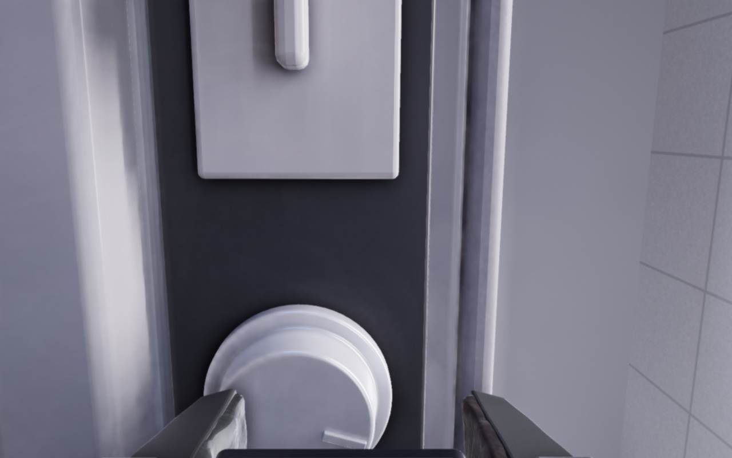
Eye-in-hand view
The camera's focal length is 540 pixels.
<question>Up or down, going by the wrist camera, to point the end effector at the spot at 253,291?</question>
<answer>up</answer>
<question>Teleop check — nudging the hand 3.7 cm forward, would it still be short of the spot at 197,243? Write 1 for yes and 0 for no.</question>
<answer>0</answer>
<question>What is the Euclidean distance from the gripper fingertips to the spot at 257,154 in centimetres? Roughly is fine.</question>
<answer>7</answer>
<question>Where does the spot at 197,243 sit, left or right, with respect to the gripper?</question>
<answer>left</answer>
